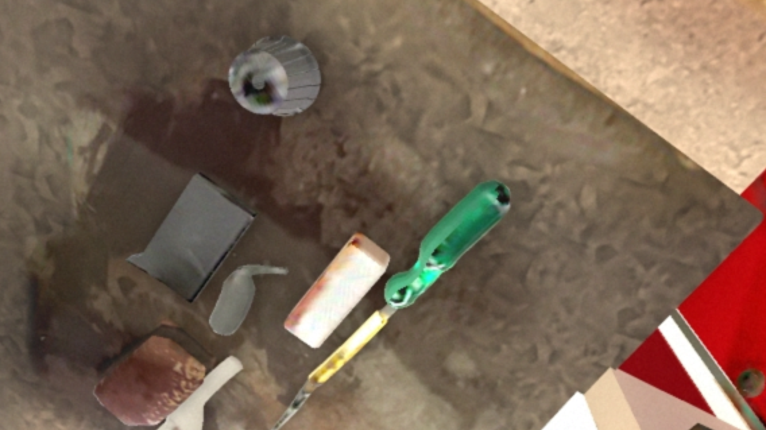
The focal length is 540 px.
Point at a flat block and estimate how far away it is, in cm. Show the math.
Pixel: (186, 227)
Opposite edges: (166, 217), (223, 259)
Apparent span = √((223 - 166)² + (259 - 217)²) = 71 px
Physical span ≈ 5.3 cm
Depth = focal length · physical span / apparent span = 540 · 5.3 / 71 = 40.3 cm
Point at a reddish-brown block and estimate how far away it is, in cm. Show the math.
Pixel: (139, 386)
Opposite edges: (128, 357), (175, 410)
Apparent span = √((175 - 128)² + (410 - 357)²) = 71 px
Physical span ≈ 6.3 cm
Depth = focal length · physical span / apparent span = 540 · 6.3 / 71 = 47.9 cm
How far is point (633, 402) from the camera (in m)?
0.411
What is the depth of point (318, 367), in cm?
45.4
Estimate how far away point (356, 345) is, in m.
0.432
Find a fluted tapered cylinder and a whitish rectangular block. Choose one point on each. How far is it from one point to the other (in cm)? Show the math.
Fluted tapered cylinder: pixel (263, 85), depth ≈ 33.8 cm
Whitish rectangular block: pixel (317, 303), depth ≈ 40.8 cm
Offset in the image plane ≈ 14.4 cm
Depth offset = 40.8 - 33.8 = 7.0 cm
Distance = √(offset in the image plane² + depth offset²) = √(14.4² + 7.0²) = 16.0 cm
